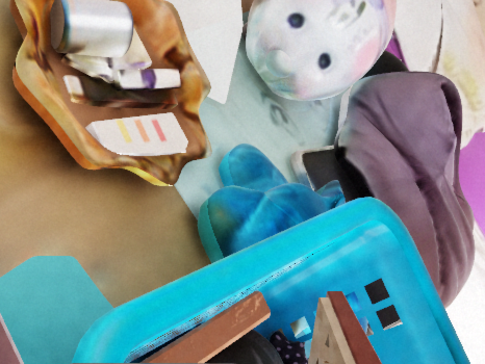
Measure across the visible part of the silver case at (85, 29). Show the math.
True span ~ 4.8 cm
Edges: (51, 29), (132, 29)
Span in the image = 132 - 51 = 81 px
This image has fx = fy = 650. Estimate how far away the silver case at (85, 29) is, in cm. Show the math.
Distance = focal length * true span / span in the image = 650 * 4.8 / 81 = 38.5 cm
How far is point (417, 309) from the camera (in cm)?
34.4
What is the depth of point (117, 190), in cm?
40.0
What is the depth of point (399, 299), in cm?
34.8
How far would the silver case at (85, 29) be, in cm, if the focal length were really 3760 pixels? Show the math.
Distance = focal length * true span / span in the image = 3760 * 4.8 / 81 = 222.8 cm
